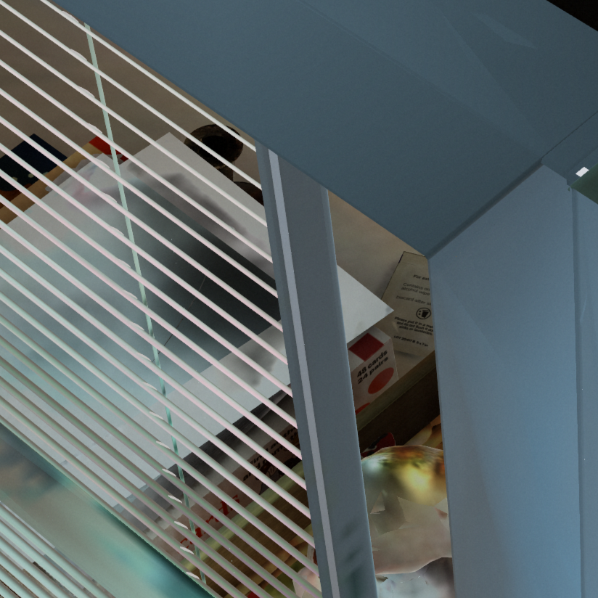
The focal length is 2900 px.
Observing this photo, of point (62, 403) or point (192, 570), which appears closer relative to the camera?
point (192, 570)

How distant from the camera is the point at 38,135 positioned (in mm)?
2061

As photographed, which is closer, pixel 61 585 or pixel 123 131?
pixel 61 585

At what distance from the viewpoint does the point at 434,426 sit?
5.555ft

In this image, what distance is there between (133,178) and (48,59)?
282mm

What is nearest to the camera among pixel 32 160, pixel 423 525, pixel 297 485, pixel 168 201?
pixel 423 525

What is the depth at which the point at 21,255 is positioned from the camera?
1.825 metres

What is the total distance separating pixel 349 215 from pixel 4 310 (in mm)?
294

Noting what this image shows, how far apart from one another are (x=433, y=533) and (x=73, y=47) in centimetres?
71.5

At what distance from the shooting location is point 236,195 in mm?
1840

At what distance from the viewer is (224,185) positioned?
6.058ft

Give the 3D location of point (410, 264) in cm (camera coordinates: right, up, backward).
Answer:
(7.5, 2.3, -194.6)

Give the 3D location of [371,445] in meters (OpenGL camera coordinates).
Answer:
(0.040, -0.082, -1.618)

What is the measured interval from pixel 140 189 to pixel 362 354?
0.193 m

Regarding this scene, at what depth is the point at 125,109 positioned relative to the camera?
2071 mm

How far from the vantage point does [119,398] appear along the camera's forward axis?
174.2cm

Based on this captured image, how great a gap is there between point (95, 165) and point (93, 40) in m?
0.271

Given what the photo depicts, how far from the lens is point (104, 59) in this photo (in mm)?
2105

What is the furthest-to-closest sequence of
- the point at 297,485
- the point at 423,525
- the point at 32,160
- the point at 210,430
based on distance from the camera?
the point at 32,160 > the point at 210,430 > the point at 297,485 > the point at 423,525

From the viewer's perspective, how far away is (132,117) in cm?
206.5

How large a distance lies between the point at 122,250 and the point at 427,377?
25.9 cm

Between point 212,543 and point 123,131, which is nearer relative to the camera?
point 212,543

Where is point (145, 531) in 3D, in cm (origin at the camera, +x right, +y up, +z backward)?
(-9.0, -13.6, -169.6)
